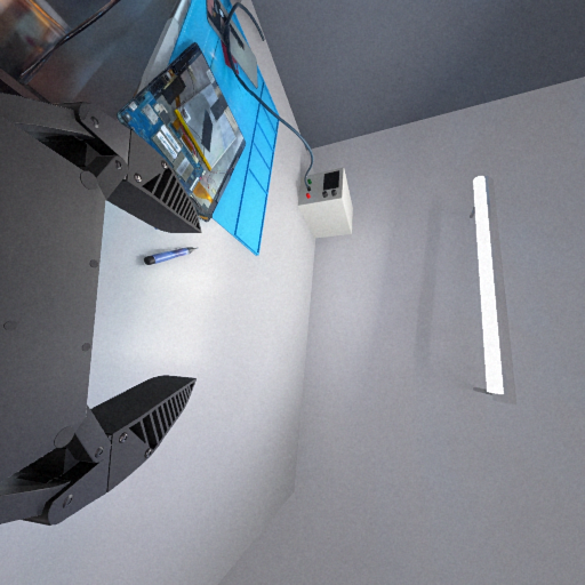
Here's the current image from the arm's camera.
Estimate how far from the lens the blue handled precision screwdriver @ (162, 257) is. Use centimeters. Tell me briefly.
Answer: The blue handled precision screwdriver @ (162, 257) sits about 30.8 centimeters away.
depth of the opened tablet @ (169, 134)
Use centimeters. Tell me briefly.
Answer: The opened tablet @ (169, 134) sits about 32.0 centimeters away.
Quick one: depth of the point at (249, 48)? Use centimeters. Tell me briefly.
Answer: That's 52.5 centimeters.
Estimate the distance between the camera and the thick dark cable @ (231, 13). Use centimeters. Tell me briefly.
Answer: It's about 45.5 centimeters away.
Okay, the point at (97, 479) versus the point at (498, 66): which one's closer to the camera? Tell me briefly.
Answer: It's the point at (97, 479).
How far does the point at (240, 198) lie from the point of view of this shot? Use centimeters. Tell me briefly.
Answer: The camera is 49.3 centimeters from the point at (240, 198).
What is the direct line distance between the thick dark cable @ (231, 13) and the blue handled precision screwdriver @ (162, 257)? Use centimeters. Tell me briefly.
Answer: It's about 52.6 centimeters.
